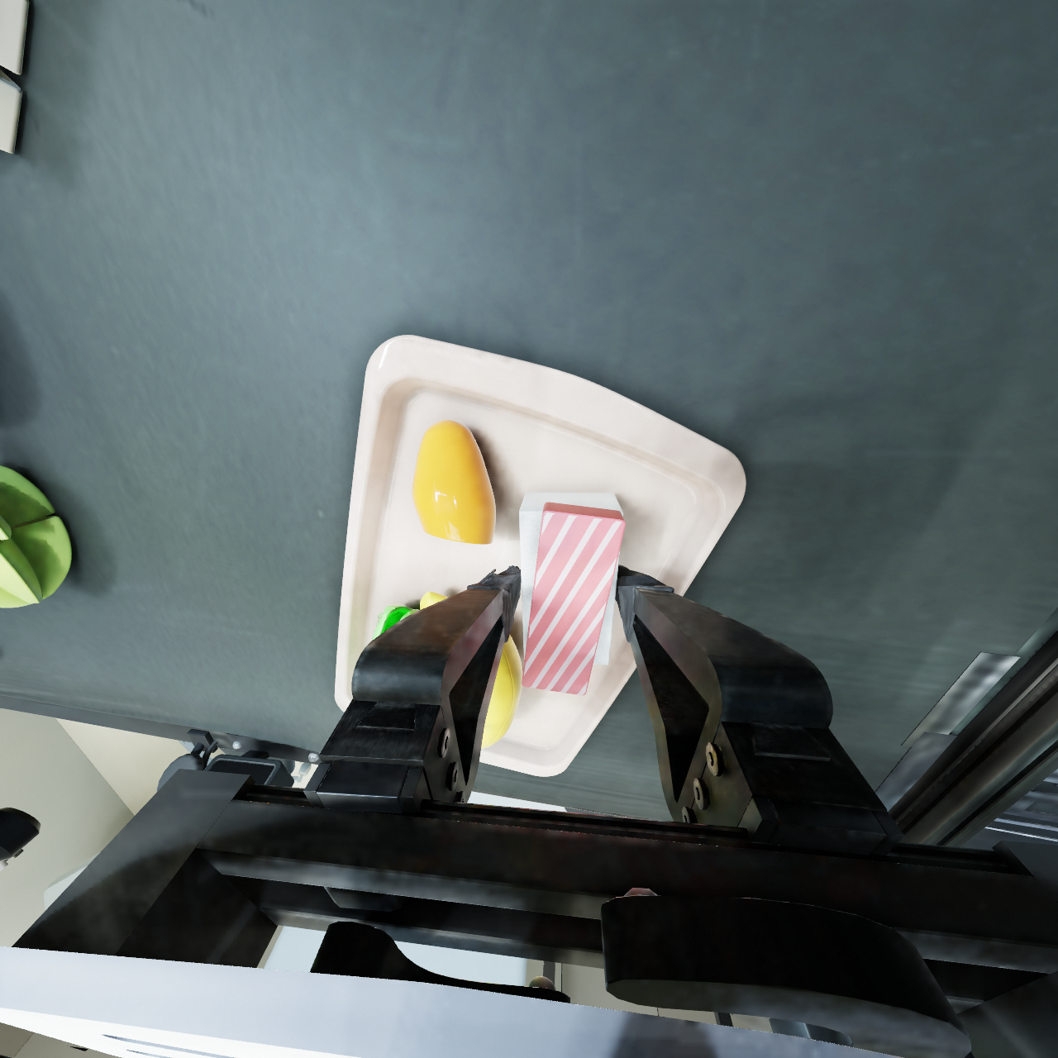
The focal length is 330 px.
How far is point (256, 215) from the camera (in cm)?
11.5
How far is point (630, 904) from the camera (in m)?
0.04
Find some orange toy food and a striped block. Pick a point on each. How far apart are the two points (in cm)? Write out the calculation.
Orange toy food: pixel (444, 465), depth: about 11.7 cm
Striped block: pixel (571, 564), depth: about 10.8 cm
Offset in the image plane: about 5.6 cm
Depth offset = 11.7 - 10.8 = 0.9 cm
Straight-line distance = sqrt(offset in the image plane^2 + depth offset^2) = sqrt(5.6^2 + 0.9^2) = 5.7 cm
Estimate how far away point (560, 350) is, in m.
0.12
